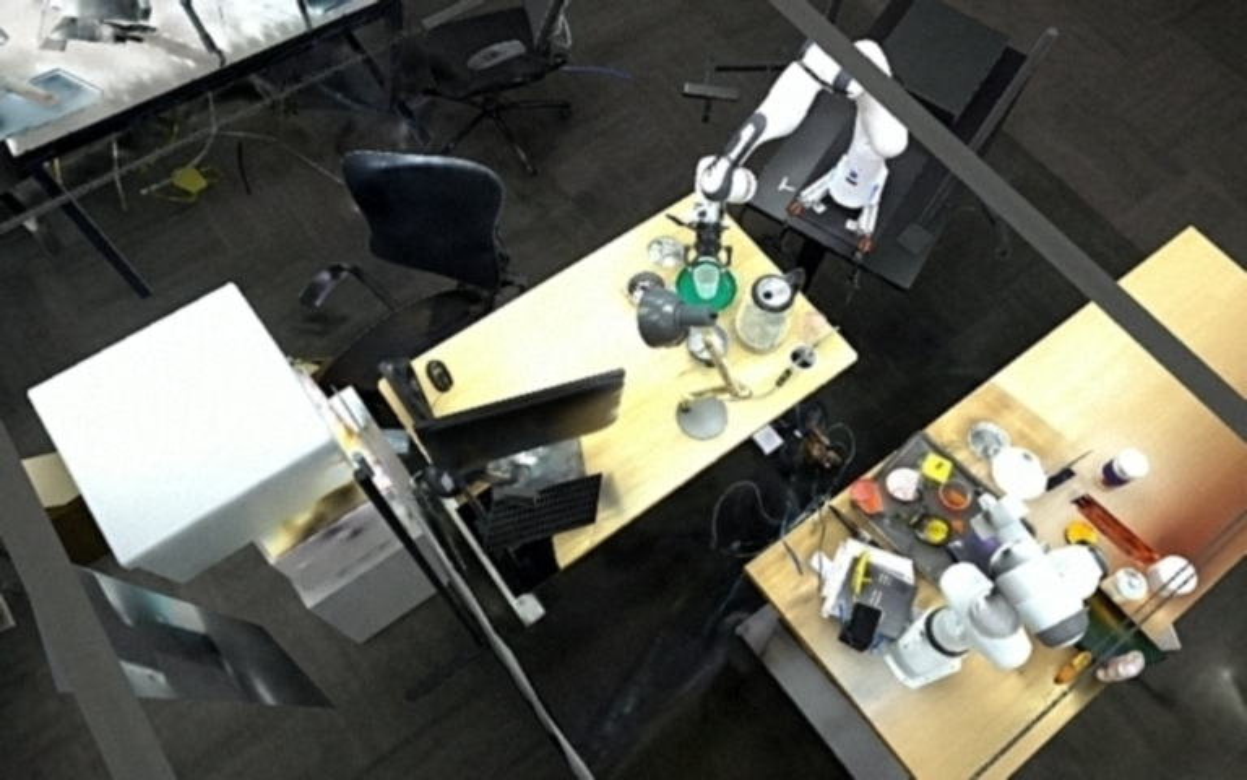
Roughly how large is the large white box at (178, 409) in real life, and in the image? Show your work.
Physical size ≈ 53.2 cm
Edge pixels: (136, 333), (251, 540)
Size in the image = √((251 − 136)² + (540 − 333)²) = 237 px
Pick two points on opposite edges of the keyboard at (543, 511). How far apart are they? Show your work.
Physical size ≈ 31.6 cm
Edge pixels: (487, 527), (598, 496)
Size in the image = √((598 − 487)² + (527 − 496)²) = 115 px
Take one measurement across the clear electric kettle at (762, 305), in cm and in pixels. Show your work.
Physical size ≈ 14.0 cm
Edge pixels: (743, 299), (792, 315)
Size in the image = √((792 − 743)² + (315 − 299)²) = 52 px
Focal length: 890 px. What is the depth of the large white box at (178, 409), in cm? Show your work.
Depth = focal length × physical size / size in the image = 890 × 53.2 / 237 = 199.8 cm
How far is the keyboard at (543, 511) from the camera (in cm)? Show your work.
Depth = focal length × physical size / size in the image = 890 × 31.6 / 115 = 244.6 cm
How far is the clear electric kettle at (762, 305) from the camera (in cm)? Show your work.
Depth = focal length × physical size / size in the image = 890 × 14.0 / 52 = 239.6 cm
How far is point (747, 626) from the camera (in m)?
3.016
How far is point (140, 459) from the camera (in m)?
1.827
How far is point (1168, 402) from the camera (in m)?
2.696
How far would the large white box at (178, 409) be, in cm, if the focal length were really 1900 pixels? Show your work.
Depth = focal length × physical size / size in the image = 1900 × 53.2 / 237 = 426.5 cm
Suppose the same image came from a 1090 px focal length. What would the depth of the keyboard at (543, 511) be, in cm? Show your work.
Depth = focal length × physical size / size in the image = 1090 × 31.6 / 115 = 299.5 cm
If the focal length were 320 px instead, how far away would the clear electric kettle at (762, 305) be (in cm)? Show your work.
Depth = focal length × physical size / size in the image = 320 × 14.0 / 52 = 86.2 cm
